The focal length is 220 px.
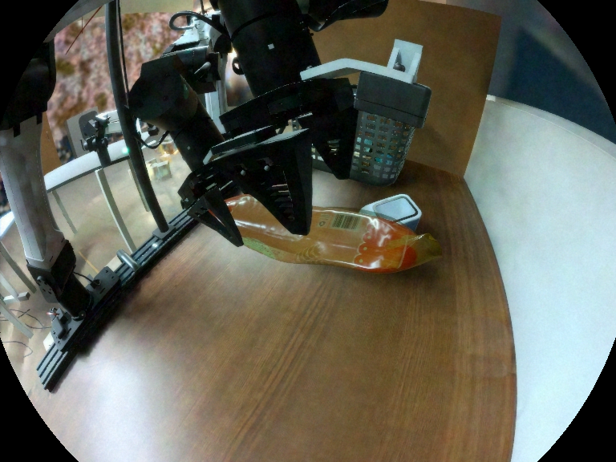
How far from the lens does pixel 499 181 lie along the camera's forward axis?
1.574ft

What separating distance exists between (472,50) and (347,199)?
77.0cm

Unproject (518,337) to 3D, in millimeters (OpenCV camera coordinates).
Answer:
(398, 201, 255)

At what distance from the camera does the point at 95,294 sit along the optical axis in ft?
0.888

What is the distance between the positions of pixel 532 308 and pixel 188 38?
72.4 centimetres

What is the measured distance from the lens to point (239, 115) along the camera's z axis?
12.3cm

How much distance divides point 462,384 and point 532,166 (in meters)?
0.481

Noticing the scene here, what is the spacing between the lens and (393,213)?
0.466 metres

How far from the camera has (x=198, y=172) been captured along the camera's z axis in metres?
0.209

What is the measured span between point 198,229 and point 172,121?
0.348 meters

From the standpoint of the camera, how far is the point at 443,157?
0.798 meters

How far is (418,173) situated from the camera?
0.768 m

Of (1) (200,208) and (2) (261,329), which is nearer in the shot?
(1) (200,208)

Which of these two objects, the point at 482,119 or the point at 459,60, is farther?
the point at 482,119

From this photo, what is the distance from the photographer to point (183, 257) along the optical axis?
414mm

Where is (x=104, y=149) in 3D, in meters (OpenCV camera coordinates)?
(-1.147, -0.459, 0.837)

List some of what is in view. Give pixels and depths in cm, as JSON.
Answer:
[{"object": "dark grey plastic basket", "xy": [377, 178], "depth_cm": 61.5}]

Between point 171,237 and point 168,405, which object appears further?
point 171,237
